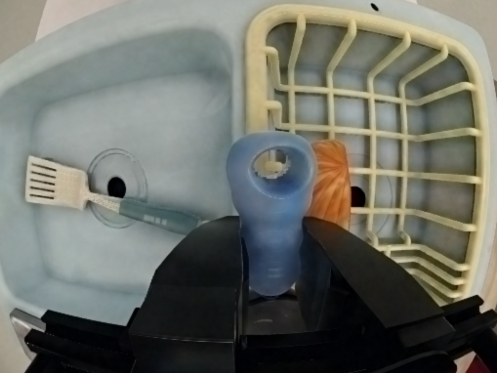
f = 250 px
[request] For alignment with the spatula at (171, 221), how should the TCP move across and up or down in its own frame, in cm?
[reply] left: 5.5 cm, down: 2.3 cm
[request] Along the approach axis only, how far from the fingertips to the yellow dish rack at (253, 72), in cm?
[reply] ~3.5 cm
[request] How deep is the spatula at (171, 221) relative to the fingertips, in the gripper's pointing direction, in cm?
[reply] ~8.3 cm
